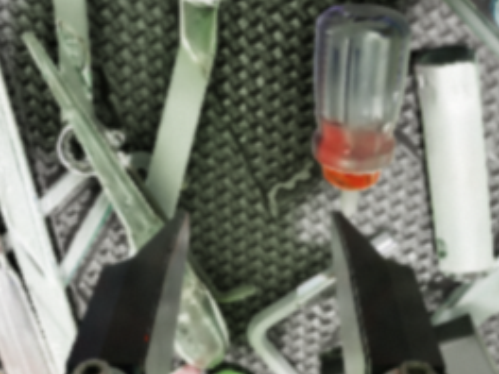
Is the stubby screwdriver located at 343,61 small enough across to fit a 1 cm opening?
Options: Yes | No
No
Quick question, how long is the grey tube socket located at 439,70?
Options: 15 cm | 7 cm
7 cm
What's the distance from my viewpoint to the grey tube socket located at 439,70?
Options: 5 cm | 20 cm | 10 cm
20 cm
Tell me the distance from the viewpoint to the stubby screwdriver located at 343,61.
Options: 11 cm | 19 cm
19 cm
